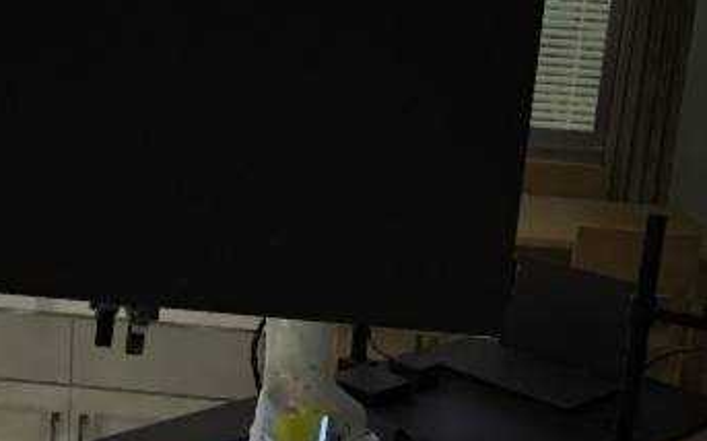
(1) depth from camera for the point at (x=369, y=3)
Round it.
Solution: 0.7 m
(2) depth from camera for the point at (x=198, y=299)
Round it.
Solution: 0.7 m
(3) depth from camera for the point at (x=337, y=66)
Round it.
Solution: 0.7 m
